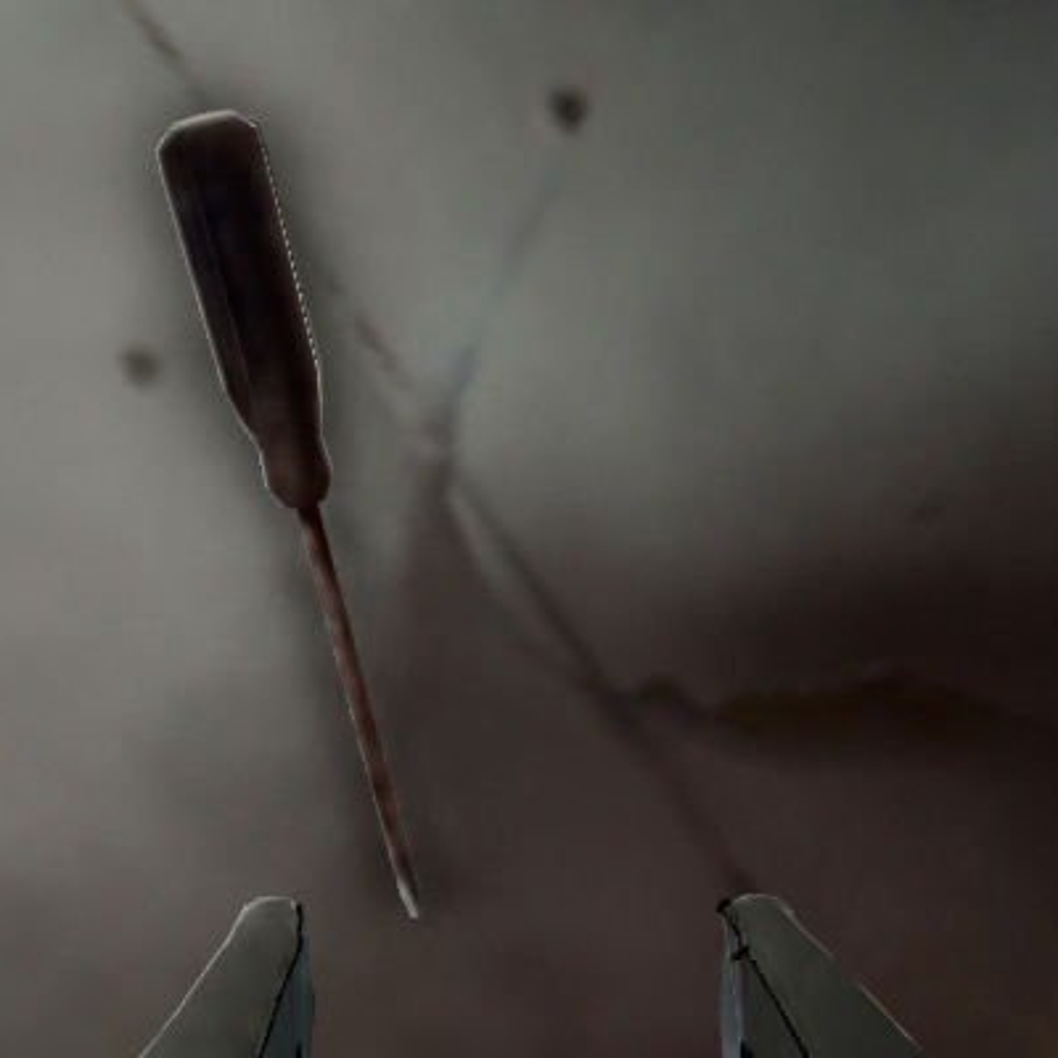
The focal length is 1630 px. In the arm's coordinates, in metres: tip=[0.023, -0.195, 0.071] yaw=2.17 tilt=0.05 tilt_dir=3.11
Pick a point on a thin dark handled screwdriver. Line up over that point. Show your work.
Thin dark handled screwdriver: at (223, 263)
Where the gripper would land: (475, 491)
Gap right in the picture ≈ -0.033 m
Gap up in the picture ≈ 0.040 m
Picture right, in the arm's axes = (cos(yaw), sin(yaw)) = (cos(2.17), sin(2.17)) = (-0.564, 0.826)
Picture up, in the arm's axes = (-sin(yaw), cos(yaw)) = (-0.826, -0.564)
Move = gap right × picture right + gap up × picture up = -0.033 × (-0.564, 0.826) + 0.040 × (-0.826, -0.564) = (-0.014, -0.050) m
Target = tip + move = (0.023, -0.195) + (-0.014, -0.050) = (0.009, -0.245) m
Length of the move = √((-0.014)² + (-0.050)²) = 0.052 m
Lined up to begin with (within 0.02 m)? 0.052 ≥ 0.02, so no
